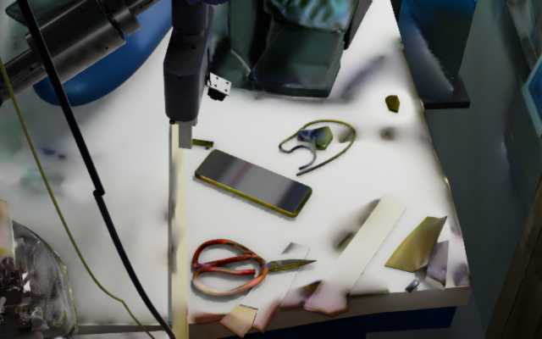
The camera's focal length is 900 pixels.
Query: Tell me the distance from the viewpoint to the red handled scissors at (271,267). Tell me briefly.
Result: Depth: 1.27 metres.
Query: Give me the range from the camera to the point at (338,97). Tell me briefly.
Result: Roughly 1.56 metres.
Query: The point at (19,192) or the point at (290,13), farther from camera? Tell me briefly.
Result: The point at (290,13), by depth.
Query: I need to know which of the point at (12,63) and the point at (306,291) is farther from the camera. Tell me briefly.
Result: The point at (306,291), I'd say.
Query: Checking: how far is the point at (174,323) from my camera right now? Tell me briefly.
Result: The camera is 1.20 metres from the point at (174,323).
